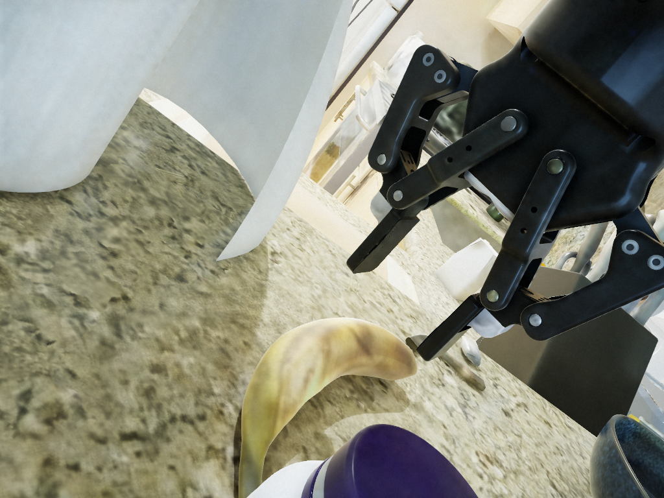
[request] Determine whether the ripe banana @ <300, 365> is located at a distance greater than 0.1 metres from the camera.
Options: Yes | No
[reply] Yes
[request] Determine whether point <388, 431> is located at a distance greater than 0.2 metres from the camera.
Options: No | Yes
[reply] No
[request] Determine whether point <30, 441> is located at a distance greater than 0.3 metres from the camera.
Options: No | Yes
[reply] No
